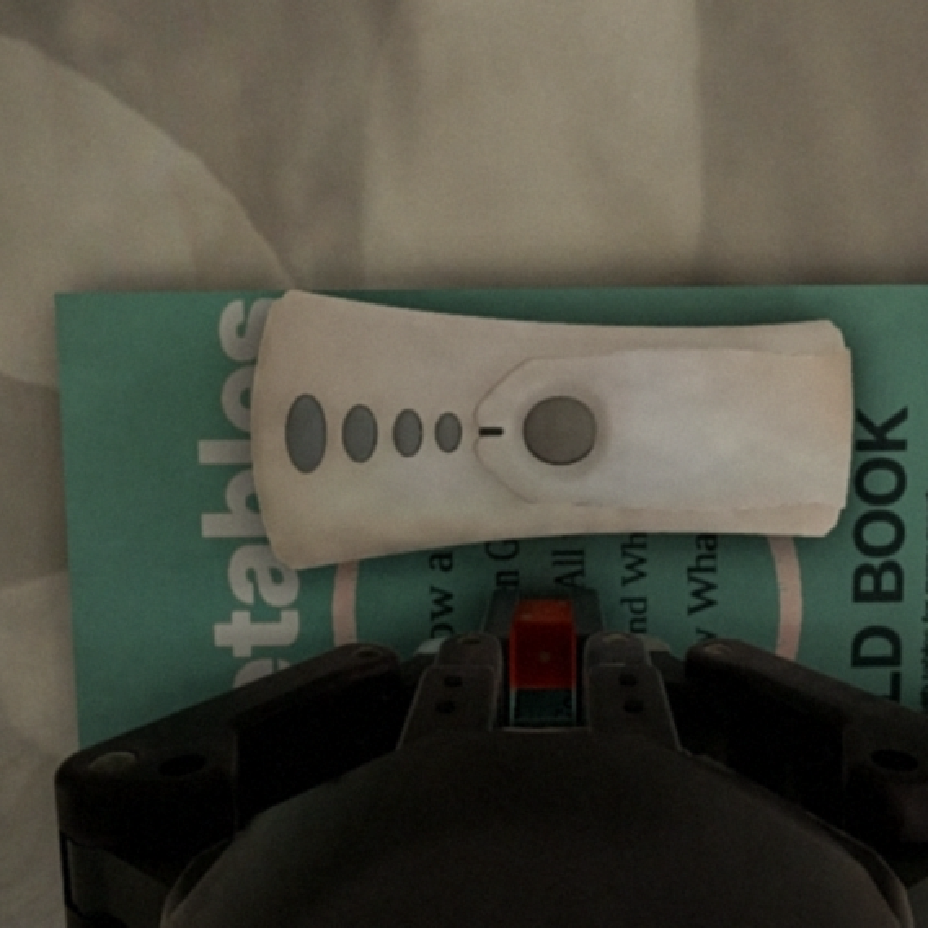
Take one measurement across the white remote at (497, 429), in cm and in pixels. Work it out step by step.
Real size ≈ 12.8 cm
Endpoints: (251, 429), (851, 429)
Size in the image = 851 - 251 = 600 px
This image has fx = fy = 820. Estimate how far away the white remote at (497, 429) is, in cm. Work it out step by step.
Distance from the camera = focal length * real size / size in the image = 820 * 12.8 / 600 = 17.5 cm
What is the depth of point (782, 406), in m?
0.176
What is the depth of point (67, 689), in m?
0.235
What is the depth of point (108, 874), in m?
0.106
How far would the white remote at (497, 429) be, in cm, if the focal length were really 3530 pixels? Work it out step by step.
Distance from the camera = focal length * real size / size in the image = 3530 * 12.8 / 600 = 75.3 cm
